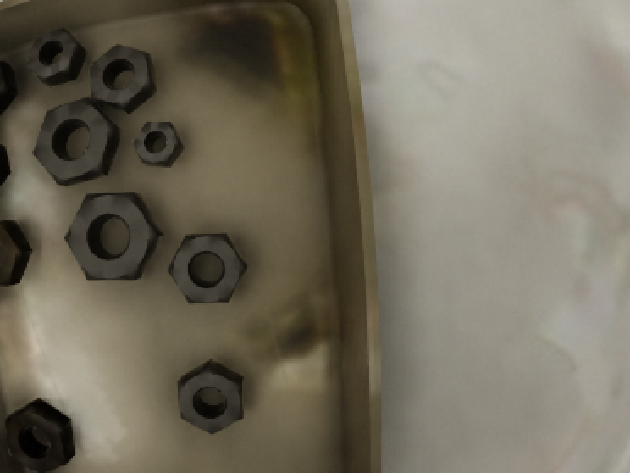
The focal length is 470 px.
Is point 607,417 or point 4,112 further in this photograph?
point 607,417

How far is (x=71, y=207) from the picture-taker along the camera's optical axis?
99mm

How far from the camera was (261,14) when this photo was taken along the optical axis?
102mm

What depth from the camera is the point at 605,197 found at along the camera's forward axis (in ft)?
0.379

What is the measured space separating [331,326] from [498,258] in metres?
0.046

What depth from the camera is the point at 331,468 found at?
10.6cm

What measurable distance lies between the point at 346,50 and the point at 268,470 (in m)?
0.097

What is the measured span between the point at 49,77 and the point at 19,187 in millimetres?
28

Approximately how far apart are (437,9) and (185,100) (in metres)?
0.067

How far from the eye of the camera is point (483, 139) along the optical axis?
0.111m

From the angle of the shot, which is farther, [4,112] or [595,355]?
[595,355]

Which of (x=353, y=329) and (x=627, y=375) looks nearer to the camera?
(x=353, y=329)

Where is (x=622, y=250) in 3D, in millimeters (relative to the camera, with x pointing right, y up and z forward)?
(89, 0, 117)

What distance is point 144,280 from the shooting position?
3.96 inches

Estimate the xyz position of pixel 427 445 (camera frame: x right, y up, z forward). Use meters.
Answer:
(0.031, -0.053, 0.111)

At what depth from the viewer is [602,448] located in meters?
0.118

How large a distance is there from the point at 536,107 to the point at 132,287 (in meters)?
0.110

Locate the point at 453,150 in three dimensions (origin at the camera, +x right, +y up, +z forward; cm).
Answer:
(3.3, 2.1, 11.0)

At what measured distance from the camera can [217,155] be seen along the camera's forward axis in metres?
0.102

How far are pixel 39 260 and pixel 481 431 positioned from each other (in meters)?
0.121

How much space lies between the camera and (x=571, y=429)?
11.6cm
